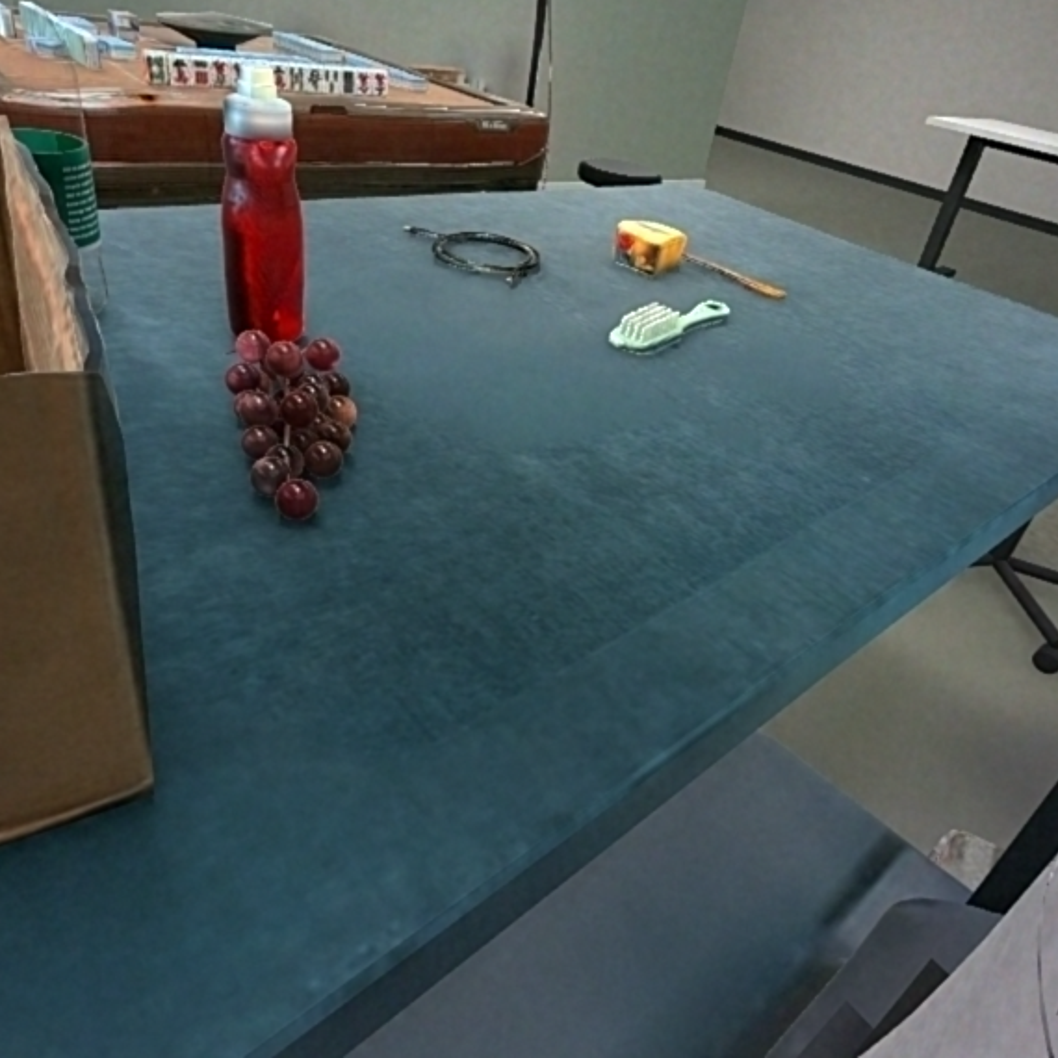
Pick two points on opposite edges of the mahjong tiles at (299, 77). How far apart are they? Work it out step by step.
True span: about 43.0 cm
Edges: (143, 66), (387, 84)
Span in pixels = sqrt((387 - 143)^2 + (84 - 66)^2) = 245 px
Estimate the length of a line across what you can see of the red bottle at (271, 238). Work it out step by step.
True span: about 5.0 cm
Edges: (223, 238), (304, 238)
Span in pixels = 304 - 223 = 81 px
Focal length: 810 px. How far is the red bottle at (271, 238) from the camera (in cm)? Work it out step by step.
Depth = focal length * true span / span in pixels = 810 * 5.0 / 81 = 50.0 cm
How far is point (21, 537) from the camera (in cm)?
19.0
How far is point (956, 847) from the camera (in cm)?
92.5
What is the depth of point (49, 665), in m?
0.21
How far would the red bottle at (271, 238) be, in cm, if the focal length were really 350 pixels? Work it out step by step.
Depth = focal length * true span / span in pixels = 350 * 5.0 / 81 = 21.6 cm
